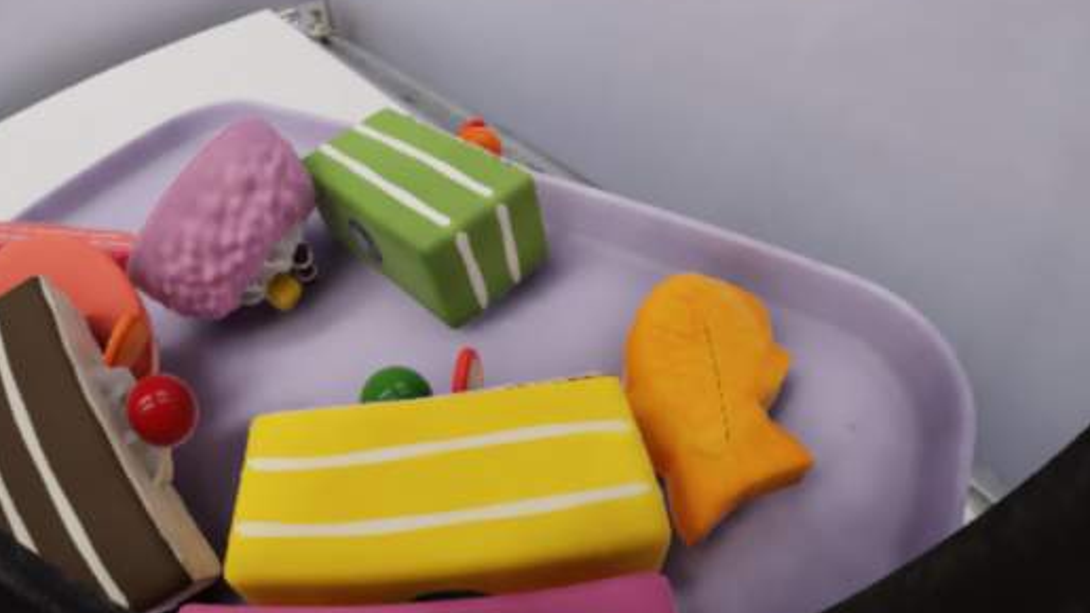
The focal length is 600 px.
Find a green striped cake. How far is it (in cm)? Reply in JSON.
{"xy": [476, 231], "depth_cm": 13.5}
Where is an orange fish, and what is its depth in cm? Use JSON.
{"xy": [696, 368], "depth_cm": 11.2}
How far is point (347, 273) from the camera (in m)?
0.17
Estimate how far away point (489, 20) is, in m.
0.31
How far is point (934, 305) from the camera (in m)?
0.15
